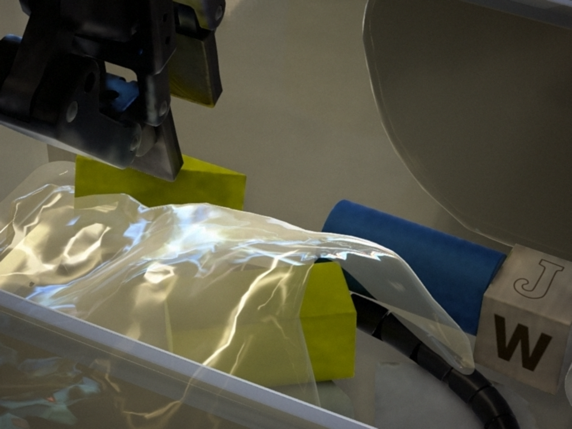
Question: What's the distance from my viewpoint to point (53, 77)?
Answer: The camera is 35.7 cm from point (53, 77).

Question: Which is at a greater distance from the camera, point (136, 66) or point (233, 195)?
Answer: Farther: point (233, 195)

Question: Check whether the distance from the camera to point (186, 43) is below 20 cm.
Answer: Nope

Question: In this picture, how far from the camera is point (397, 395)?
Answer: Approximately 44.0 cm.

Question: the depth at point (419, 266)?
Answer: Point (419, 266) sits about 44.8 cm away.

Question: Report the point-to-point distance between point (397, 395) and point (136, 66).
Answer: Roughly 13.4 cm.

